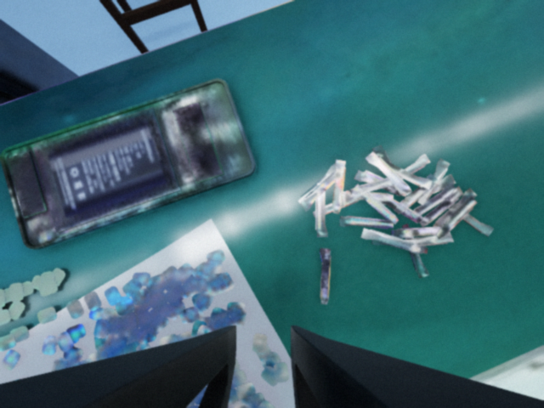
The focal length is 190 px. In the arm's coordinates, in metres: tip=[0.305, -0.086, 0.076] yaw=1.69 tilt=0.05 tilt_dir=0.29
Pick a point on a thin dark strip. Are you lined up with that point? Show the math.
Thin dark strip: at (325, 251)
Going straight down, the gripper lands at: (266, 294)
Error right in the image ≈ 0.042 m
Error up in the image ≈ 0.030 m
Image right, in the arm's axes = (cos(yaw), sin(yaw)) = (cos(1.69), sin(1.69)) = (-0.119, 0.993)
Image up, in the arm's axes = (-sin(yaw), cos(yaw)) = (-0.993, -0.119)
Move = error right × image right + error up × image up = 0.042 × (-0.119, 0.993) + 0.030 × (-0.993, -0.119) = (-0.035, 0.038) m
Goal = tip + move = (0.305, -0.086) + (-0.035, 0.038) = (0.270, -0.048) m
Length of the move = √((-0.035)² + 0.038²) = 0.052 m
Lined up (within 0.02 m)? 0.052 ≥ 0.02, so no
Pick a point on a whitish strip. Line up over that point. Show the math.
Whitish strip: at (360, 174)
Going straight down, the gripper lands at: (266, 294)
Error right in the image ≈ 0.066 m
Error up in the image ≈ 0.084 m
Image right, in the arm's axes = (cos(yaw), sin(yaw)) = (cos(1.69), sin(1.69)) = (-0.119, 0.993)
Image up, in the arm's axes = (-sin(yaw), cos(yaw)) = (-0.993, -0.119)
Move = error right × image right + error up × image up = 0.066 × (-0.119, 0.993) + 0.084 × (-0.993, -0.119) = (-0.091, 0.056) m
Goal = tip + move = (0.305, -0.086) + (-0.091, 0.056) = (0.214, -0.030) m
Length of the move = √((-0.091)² + 0.056²) = 0.107 m
Lined up already (within 0.02 m)? 0.107 ≥ 0.02, so no
